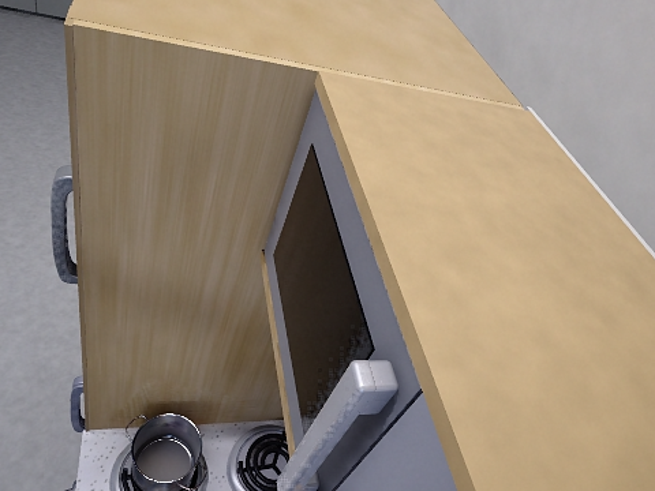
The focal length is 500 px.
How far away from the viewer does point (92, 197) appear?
0.435m

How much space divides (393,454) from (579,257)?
17.3cm

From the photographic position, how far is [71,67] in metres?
0.348

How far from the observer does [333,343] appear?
324 millimetres

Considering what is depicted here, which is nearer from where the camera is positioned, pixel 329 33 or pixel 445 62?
pixel 329 33

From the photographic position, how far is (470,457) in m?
0.196

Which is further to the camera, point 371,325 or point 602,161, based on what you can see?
point 602,161

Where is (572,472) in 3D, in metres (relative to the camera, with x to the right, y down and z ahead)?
(0.099, 0.092, 0.206)

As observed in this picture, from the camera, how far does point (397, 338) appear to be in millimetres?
250

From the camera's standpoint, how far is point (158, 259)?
1.669 ft

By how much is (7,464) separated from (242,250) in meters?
1.099

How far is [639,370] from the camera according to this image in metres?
0.262

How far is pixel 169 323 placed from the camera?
23.27 inches

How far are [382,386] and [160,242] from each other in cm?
32.3

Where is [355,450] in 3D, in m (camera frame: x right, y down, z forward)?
(0.016, 0.117, 0.287)

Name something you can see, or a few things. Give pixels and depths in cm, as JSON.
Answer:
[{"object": "freezer door", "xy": [66, 182], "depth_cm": 47.8}, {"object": "silver metal pot", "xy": [161, 439], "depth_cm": 74.6}, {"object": "microwave door", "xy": [319, 318], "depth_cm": 35.1}]

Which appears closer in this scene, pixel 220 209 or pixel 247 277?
pixel 220 209

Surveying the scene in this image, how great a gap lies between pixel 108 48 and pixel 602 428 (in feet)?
1.217
